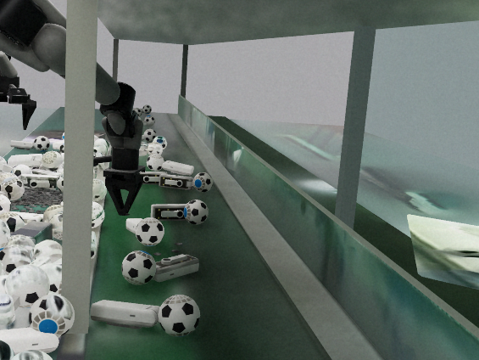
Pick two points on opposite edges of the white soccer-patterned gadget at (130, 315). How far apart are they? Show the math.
True size ≈ 17.7 cm
Edges: (90, 315), (199, 315)
Size in the image = 199 − 90 = 109 px
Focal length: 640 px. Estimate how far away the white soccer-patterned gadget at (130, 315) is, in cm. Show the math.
Distance = focal length × true size / size in the image = 640 × 17.7 / 109 = 103.9 cm
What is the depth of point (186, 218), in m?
1.632
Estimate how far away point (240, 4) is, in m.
0.903
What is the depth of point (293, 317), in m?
1.093
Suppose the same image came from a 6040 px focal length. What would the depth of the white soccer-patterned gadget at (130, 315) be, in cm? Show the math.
Distance = focal length × true size / size in the image = 6040 × 17.7 / 109 = 980.8 cm
